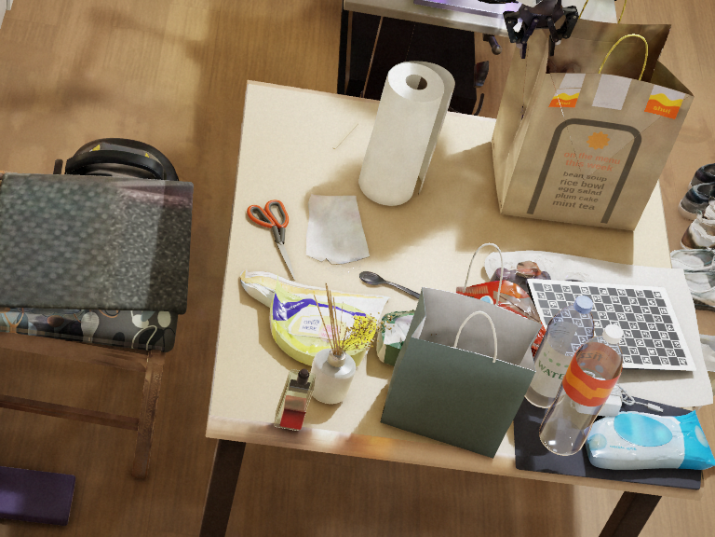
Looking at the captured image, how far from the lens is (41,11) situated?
14.268 ft

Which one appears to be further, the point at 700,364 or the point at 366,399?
the point at 700,364

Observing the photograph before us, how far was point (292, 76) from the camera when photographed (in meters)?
4.365

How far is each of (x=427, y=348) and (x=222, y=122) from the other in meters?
1.884

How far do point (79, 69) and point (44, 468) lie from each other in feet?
4.385

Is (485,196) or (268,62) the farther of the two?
(268,62)

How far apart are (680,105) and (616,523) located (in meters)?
0.802

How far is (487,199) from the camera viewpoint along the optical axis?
3.062 m

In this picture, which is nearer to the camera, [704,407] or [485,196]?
[485,196]

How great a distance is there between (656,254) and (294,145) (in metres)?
0.768

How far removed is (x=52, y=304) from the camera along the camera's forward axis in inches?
120.18

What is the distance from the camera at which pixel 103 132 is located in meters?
4.068

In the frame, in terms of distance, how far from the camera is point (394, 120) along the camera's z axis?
2.838m

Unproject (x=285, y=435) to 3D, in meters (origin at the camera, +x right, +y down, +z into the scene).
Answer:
(-0.124, 0.288, 2.587)

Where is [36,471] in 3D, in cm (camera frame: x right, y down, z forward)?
(-70.3, 44.4, 329.3)

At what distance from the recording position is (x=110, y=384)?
3.520m

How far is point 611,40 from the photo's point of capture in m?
2.928
